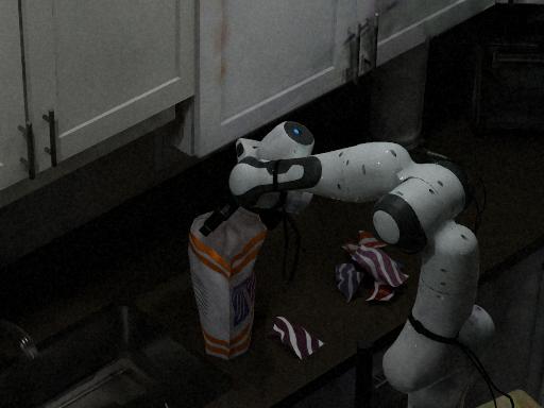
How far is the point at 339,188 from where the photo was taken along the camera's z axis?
4.001 meters

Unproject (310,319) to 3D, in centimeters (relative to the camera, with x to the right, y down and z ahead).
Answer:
(8.5, 25.4, 462.3)

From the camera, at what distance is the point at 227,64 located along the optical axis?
4280mm

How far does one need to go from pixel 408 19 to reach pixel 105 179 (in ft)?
2.495

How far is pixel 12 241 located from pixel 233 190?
2.107 ft

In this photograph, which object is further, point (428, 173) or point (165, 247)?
point (165, 247)

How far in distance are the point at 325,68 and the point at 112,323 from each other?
75.5 cm

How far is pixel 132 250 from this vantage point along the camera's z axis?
4799 millimetres

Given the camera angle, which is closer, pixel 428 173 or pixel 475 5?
pixel 428 173

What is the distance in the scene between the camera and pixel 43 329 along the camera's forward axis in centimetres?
457.7

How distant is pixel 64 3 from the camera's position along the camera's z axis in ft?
12.710

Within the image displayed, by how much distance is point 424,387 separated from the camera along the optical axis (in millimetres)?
4026

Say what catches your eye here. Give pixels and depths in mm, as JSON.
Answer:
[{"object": "red snack packet", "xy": [384, 291], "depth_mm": 4658}, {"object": "purple striped snack packet", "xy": [346, 286], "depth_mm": 4681}]

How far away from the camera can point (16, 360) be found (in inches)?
177.94

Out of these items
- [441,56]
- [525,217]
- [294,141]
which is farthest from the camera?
[441,56]

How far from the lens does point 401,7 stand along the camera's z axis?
15.103 ft

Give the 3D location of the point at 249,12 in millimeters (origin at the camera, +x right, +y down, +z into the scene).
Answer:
(-46, -388, 4249)

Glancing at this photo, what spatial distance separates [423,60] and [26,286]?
109.9cm
